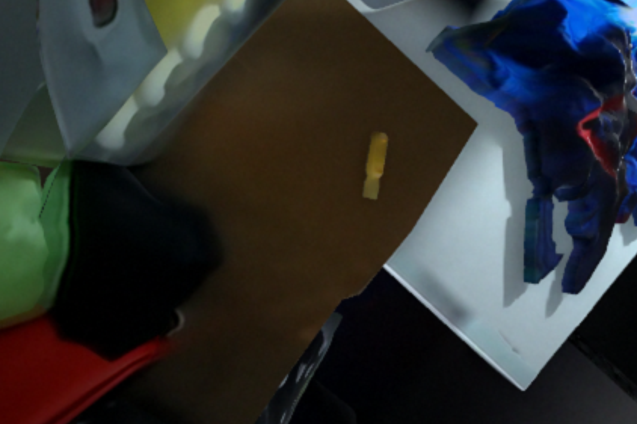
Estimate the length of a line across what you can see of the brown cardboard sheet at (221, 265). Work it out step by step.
Real span: about 39.6 cm
Endpoints: (126, 399), (385, 36)
Span in the image = sqrt((385 - 126)^2 + (399 - 36)^2) = 446 px
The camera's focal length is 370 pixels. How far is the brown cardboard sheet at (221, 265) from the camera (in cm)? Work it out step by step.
Depth = focal length * real span / span in the image = 370 * 39.6 / 446 = 32.9 cm
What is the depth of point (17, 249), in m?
0.255
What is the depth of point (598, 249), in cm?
33.8
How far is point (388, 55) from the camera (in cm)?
34.9
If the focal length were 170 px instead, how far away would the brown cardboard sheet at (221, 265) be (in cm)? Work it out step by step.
Depth = focal length * real span / span in the image = 170 * 39.6 / 446 = 15.1 cm
